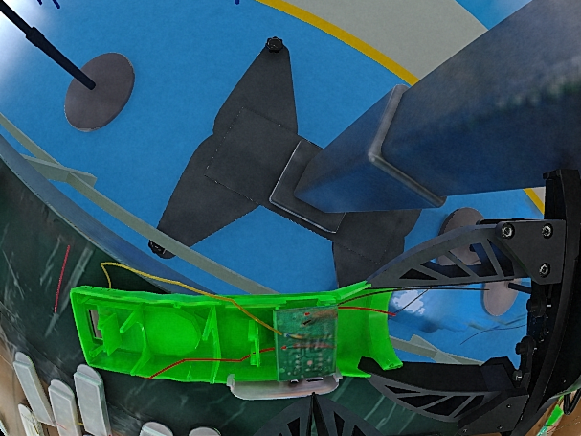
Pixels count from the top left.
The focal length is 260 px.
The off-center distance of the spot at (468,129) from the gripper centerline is 10.4 cm to the right.
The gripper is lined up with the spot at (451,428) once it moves 12.5 cm to the right and 11.7 cm down.
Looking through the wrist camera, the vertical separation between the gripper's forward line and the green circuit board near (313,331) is 2.7 cm up.
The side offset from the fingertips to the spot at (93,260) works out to 11.3 cm to the left.
